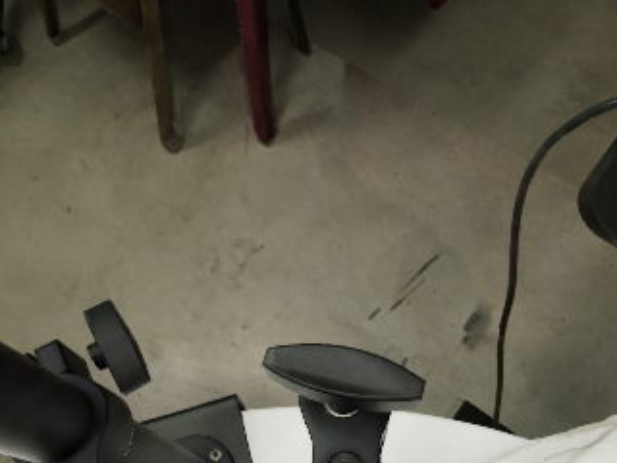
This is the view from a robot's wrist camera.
- distance camera to the point at column 324, row 39 (cm): 154
- distance camera to the point at column 199, row 62 (cm): 153
- distance camera to the point at column 251, row 429 (cm): 38
- distance camera to the point at column 160, row 442 (cm): 27
- distance camera to the point at column 203, row 147 (cm): 139
- distance camera to the point at column 62, row 24 (cm): 163
